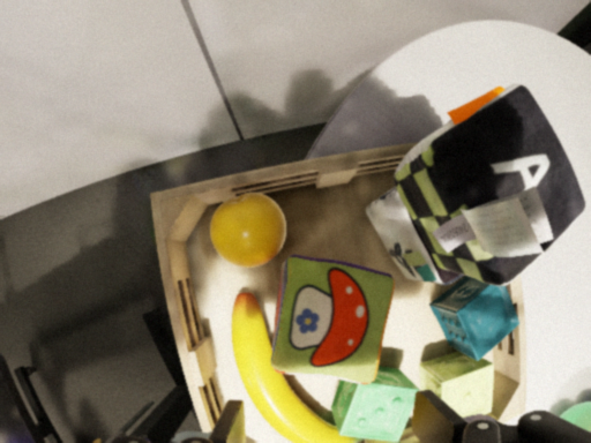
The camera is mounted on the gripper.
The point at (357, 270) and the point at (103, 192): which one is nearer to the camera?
It's the point at (357, 270).
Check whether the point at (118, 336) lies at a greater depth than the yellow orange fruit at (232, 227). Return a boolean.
True
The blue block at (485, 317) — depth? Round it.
I'd estimate 8 inches.
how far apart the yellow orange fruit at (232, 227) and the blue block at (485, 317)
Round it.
Looks like 9 inches.
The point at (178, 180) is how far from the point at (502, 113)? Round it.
Just about 42 inches.
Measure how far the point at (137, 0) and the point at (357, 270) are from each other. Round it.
About 20 inches apart.
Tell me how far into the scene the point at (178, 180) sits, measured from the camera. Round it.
Estimated at 41 inches.
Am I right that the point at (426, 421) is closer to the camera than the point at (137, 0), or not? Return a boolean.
True
